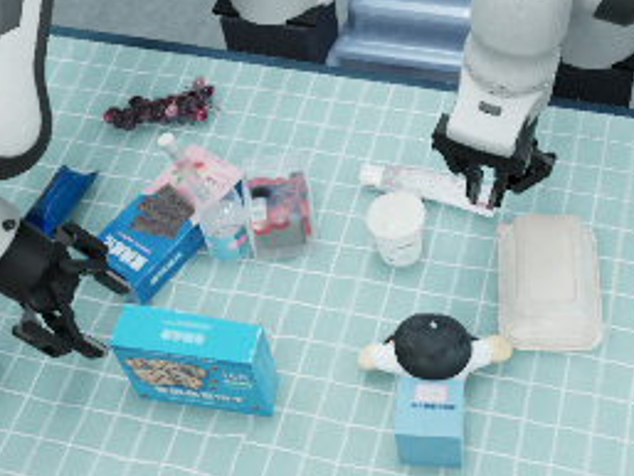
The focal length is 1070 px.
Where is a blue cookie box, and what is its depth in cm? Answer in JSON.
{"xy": [186, 373], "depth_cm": 120.0}
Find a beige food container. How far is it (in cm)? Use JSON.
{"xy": [531, 287], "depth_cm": 127.9}
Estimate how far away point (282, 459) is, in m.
1.221
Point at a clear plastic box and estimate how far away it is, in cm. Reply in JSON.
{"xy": [272, 205], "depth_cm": 134.3}
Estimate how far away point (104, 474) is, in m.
1.225
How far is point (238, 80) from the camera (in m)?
1.590
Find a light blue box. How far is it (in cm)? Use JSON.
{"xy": [415, 432], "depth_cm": 114.3}
